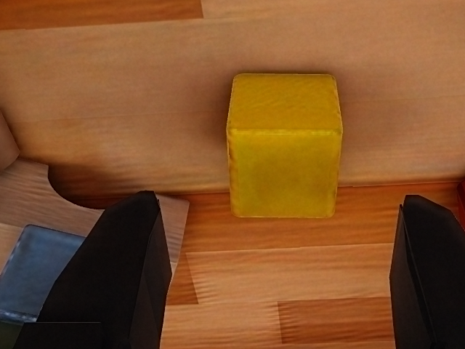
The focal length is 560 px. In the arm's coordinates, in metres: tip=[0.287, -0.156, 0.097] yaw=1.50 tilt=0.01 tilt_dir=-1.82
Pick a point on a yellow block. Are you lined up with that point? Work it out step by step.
Yellow block: pixel (303, 108)
Going straight down, the gripper lands at: (279, 177)
Error right in the image ≈ 0.006 m
Error up in the image ≈ 0.014 m
Image right, in the arm's axes = (cos(yaw), sin(yaw)) = (cos(1.50), sin(1.50)) = (0.071, 0.997)
Image up, in the arm's axes = (-sin(yaw), cos(yaw)) = (-0.997, 0.071)
Move = error right × image right + error up × image up = 0.006 × (0.071, 0.997) + 0.014 × (-0.997, 0.071) = (-0.014, 0.007) m
New position = tip + move = (0.287, -0.156) + (-0.014, 0.007) = (0.273, -0.149) m
Length of the move = √((-0.014)² + 0.007²) = 0.016 m
Lined up (within 0.02 m)? 0.016 < 0.02, so yes
